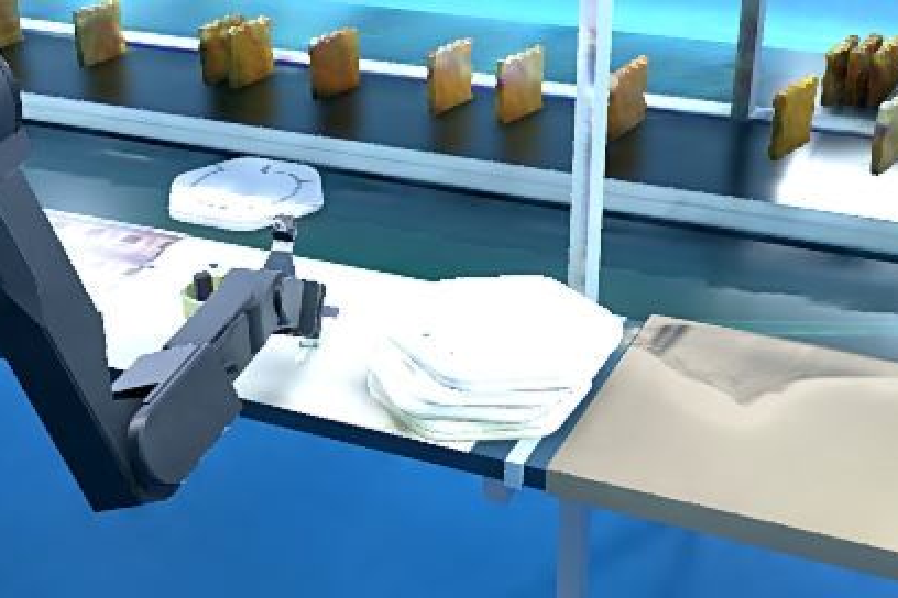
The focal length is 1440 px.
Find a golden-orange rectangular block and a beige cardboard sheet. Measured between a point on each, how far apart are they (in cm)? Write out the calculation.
Golden-orange rectangular block: pixel (520, 102), depth ≈ 251.3 cm
Beige cardboard sheet: pixel (778, 447), depth ≈ 157.8 cm
Difference across the image ≈ 59.1 cm
Depth difference = 251.3 - 157.8 = 93.5 cm
Distance = √(difference across the image² + depth difference²) = √(59.1² + 93.5²) = 110.6 cm
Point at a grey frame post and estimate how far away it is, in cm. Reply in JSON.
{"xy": [599, 80], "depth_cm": 167.3}
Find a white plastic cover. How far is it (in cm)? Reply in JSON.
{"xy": [406, 370], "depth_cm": 164.0}
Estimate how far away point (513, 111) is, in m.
2.505
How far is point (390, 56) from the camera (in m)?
2.812
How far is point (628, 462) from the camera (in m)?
1.566
